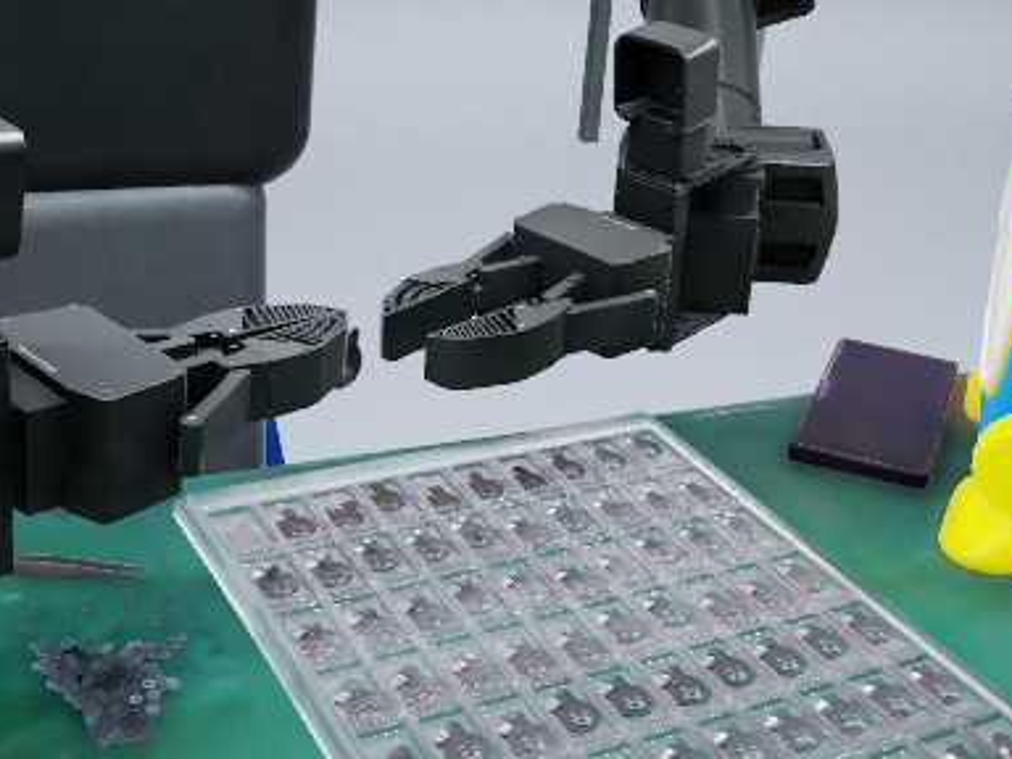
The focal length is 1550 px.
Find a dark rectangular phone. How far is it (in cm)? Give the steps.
Location: (863, 383)
Opposite edges: (812, 395), (940, 427)
Apparent size = √((940 - 812)² + (427 - 395)²) = 132 px
True size ≈ 7.8 cm
Distance from the camera = focal length · true size / apparent size = 1550 · 7.8 / 132 = 91.6 cm
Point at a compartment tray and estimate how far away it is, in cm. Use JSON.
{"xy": [726, 589], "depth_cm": 74.8}
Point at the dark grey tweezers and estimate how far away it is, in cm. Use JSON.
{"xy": [77, 567], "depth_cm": 72.5}
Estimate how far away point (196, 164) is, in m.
0.857
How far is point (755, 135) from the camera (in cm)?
94.3
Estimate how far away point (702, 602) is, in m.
0.735
